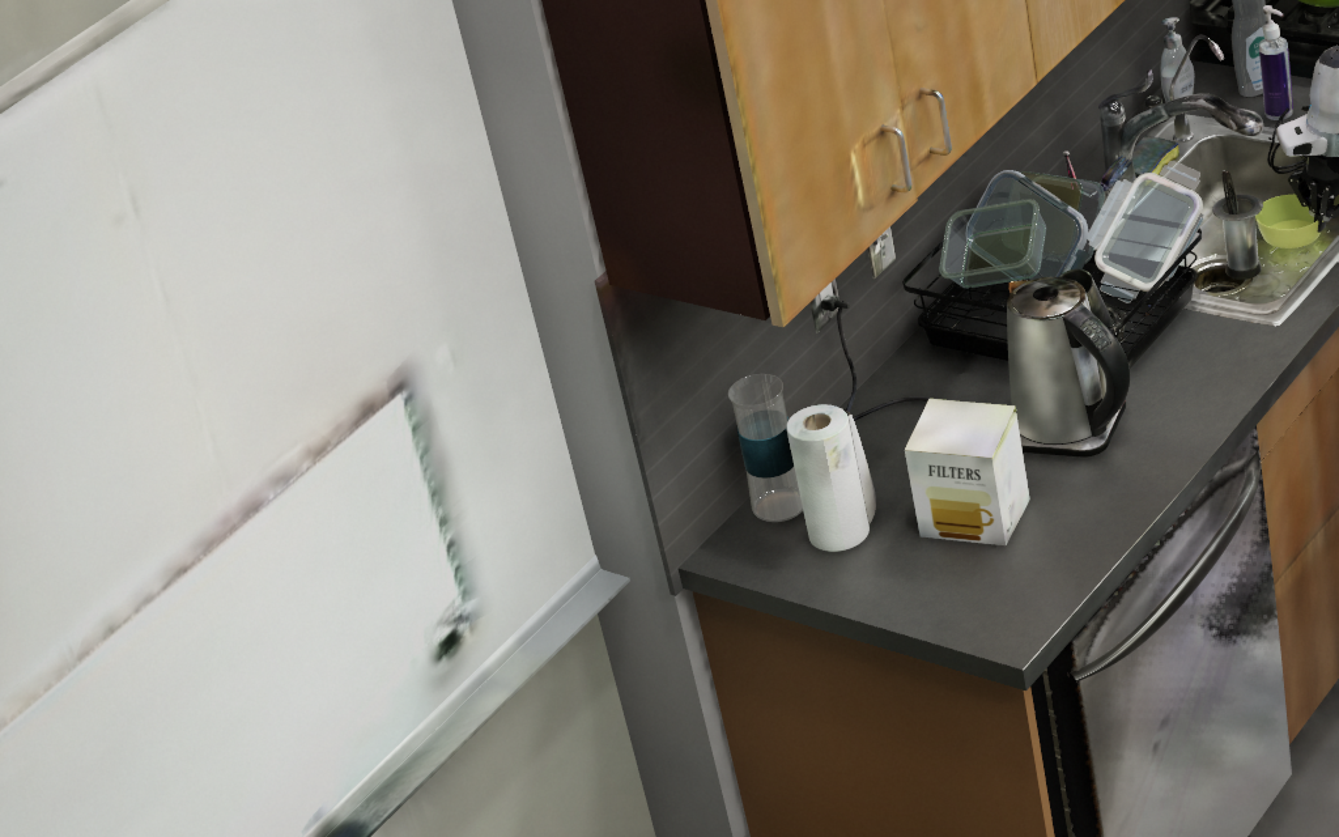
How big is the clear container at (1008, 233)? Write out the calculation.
Actual size ≈ 16.9 cm
Edges: (941, 252), (1044, 236)
Size in pixels = √((1044 − 941)² + (252 − 236)²) = 104 px
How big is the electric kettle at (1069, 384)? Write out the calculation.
Actual size ≈ 25.2 cm
Edges: (1064, 277), (1072, 443)
Size in pixels = √((1072 − 1064)² + (443 − 277)²) = 166 px
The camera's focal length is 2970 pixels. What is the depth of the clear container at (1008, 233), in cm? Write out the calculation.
Depth = focal length × actual size ÷ size in pixels = 2970 × 16.9 ÷ 104 = 482.6 cm
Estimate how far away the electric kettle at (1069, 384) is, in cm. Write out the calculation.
Depth = focal length × actual size ÷ size in pixels = 2970 × 25.2 ÷ 166 = 450.9 cm
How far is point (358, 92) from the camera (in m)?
3.913
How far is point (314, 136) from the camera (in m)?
3.863
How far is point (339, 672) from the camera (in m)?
4.124
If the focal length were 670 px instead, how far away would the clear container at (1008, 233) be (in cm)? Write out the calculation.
Depth = focal length × actual size ÷ size in pixels = 670 × 16.9 ÷ 104 = 108.9 cm
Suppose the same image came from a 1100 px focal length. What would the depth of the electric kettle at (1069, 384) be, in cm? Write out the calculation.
Depth = focal length × actual size ÷ size in pixels = 1100 × 25.2 ÷ 166 = 167.0 cm
